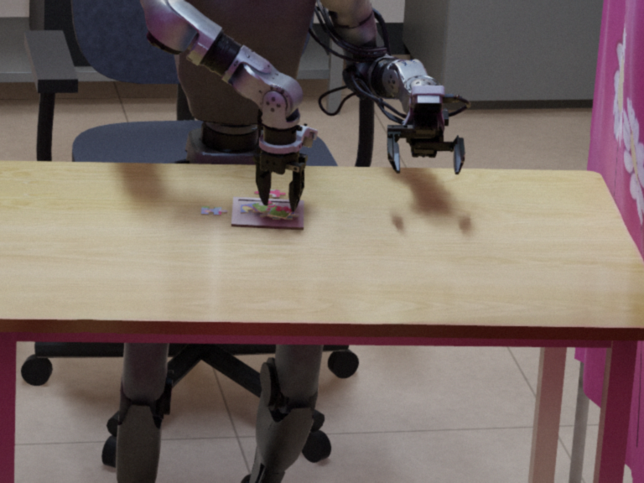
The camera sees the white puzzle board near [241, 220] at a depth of 4.4 m.
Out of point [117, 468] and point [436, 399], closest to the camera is point [117, 468].
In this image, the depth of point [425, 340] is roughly 4.2 m.
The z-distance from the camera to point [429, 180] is 4.6 m.
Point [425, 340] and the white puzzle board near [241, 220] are 0.4 m apart.
